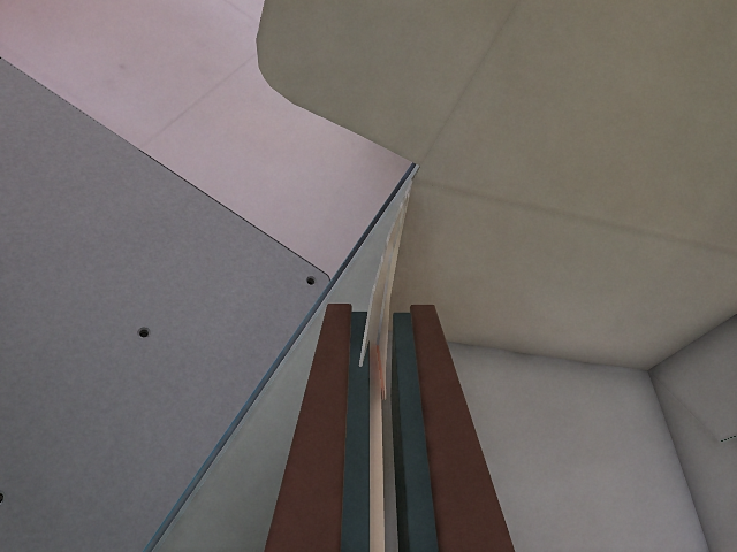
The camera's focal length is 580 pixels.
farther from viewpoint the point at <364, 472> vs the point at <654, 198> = the point at <654, 198>
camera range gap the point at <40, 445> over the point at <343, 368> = 0.44 metres
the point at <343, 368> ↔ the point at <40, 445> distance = 0.54 metres
